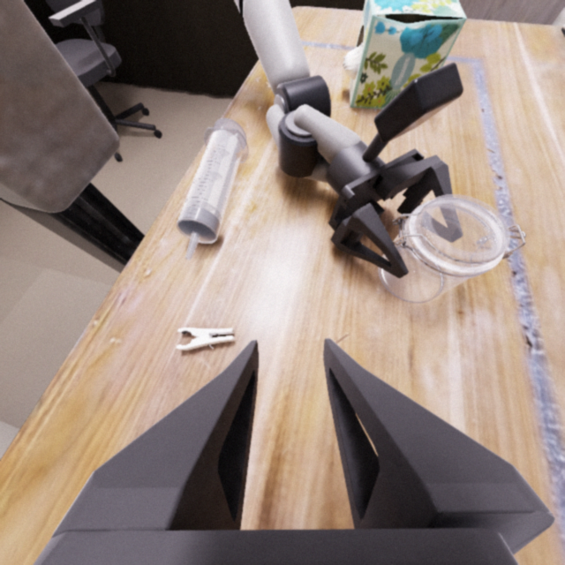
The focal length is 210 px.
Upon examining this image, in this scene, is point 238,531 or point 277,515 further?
point 277,515

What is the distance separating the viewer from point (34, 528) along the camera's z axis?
0.174 metres

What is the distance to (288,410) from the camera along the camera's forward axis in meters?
0.204

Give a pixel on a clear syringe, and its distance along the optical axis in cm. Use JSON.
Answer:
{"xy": [222, 157], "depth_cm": 28.1}

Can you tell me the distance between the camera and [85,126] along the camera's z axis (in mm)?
294

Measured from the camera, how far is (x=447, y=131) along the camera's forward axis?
14.36 inches

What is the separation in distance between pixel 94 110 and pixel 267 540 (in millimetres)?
468

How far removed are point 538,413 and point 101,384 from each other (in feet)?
1.387

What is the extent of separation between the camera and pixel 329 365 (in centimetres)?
9.8

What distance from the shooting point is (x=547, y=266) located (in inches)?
10.18

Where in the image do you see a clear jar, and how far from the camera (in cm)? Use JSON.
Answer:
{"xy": [438, 237], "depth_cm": 17.2}

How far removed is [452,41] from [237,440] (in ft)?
1.747

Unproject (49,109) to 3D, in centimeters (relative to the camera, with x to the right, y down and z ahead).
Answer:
(-27.9, -20.8, 25.5)

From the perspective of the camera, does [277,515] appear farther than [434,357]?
No

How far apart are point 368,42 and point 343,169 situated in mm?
256

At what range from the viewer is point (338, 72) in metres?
0.449

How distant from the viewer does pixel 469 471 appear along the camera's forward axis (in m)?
0.038

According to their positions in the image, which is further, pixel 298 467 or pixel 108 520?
pixel 298 467

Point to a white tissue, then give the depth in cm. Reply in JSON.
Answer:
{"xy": [353, 64], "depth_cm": 36.0}

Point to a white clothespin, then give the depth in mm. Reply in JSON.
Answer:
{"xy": [201, 335], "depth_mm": 222}

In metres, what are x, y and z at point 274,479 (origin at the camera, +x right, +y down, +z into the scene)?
(-0.006, 0.170, 0.183)
